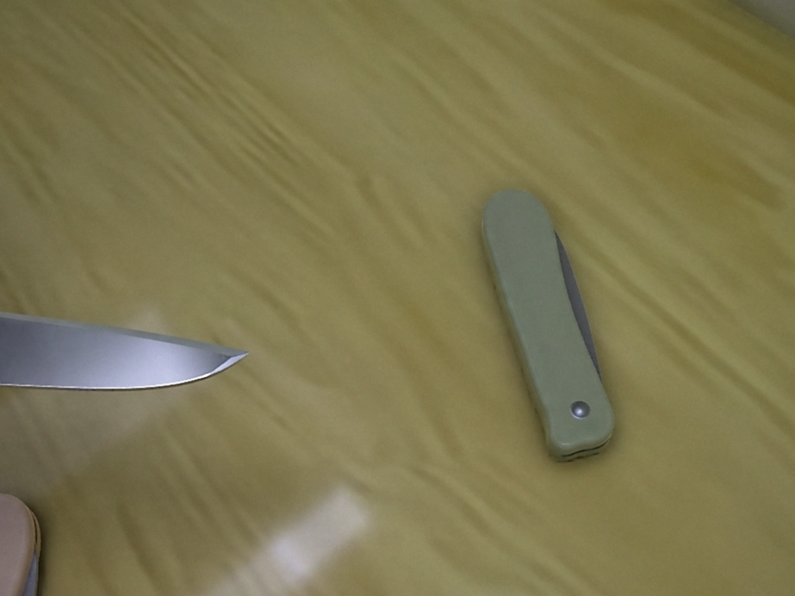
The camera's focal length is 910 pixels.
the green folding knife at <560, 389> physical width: 2.6 centimeters
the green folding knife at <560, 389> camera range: 27.6 centimeters
